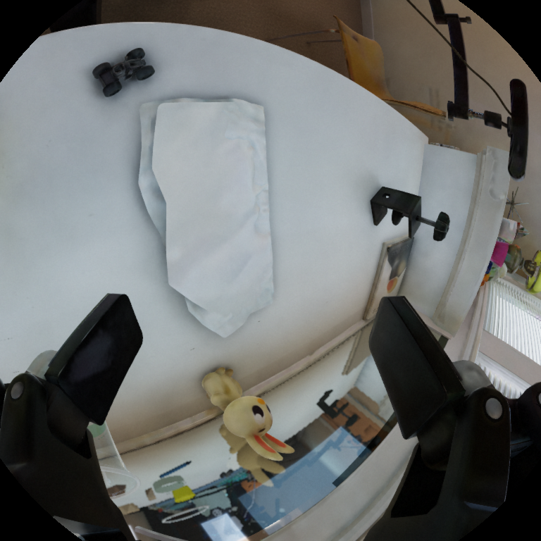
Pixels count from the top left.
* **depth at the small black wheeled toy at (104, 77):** 7.7 centimeters
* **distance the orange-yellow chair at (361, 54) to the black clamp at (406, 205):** 98.1 centimeters
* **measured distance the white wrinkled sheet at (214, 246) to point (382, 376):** 15.4 centimeters
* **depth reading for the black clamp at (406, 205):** 28.1 centimeters
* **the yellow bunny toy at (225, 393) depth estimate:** 23.3 centimeters
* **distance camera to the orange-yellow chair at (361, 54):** 63.6 centimeters
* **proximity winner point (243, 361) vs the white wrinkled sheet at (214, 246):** the white wrinkled sheet at (214, 246)
